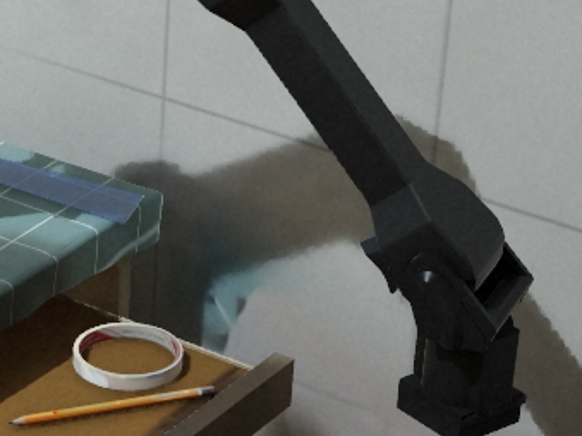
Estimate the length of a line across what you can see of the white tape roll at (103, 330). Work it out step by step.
Real size: about 8.4 cm
Edges: (73, 357), (181, 357)
Size in pixels = 181 - 73 = 108 px
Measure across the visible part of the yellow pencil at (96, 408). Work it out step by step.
Real size: about 16.8 cm
Edges: (6, 423), (216, 389)
Size in pixels = sqrt((216 - 6)^2 + (423 - 389)^2) = 213 px
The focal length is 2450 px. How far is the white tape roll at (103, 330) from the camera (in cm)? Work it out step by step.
Distance = focal length * real size / size in pixels = 2450 * 8.4 / 108 = 190.6 cm
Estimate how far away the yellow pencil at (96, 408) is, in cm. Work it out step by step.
Distance = focal length * real size / size in pixels = 2450 * 16.8 / 213 = 193.2 cm
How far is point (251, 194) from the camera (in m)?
2.003
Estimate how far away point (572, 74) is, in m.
1.778
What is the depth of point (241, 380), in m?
1.886
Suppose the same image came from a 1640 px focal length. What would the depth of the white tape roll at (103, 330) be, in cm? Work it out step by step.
Distance = focal length * real size / size in pixels = 1640 * 8.4 / 108 = 127.6 cm
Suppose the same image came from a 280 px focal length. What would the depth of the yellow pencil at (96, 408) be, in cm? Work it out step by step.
Distance = focal length * real size / size in pixels = 280 * 16.8 / 213 = 22.1 cm
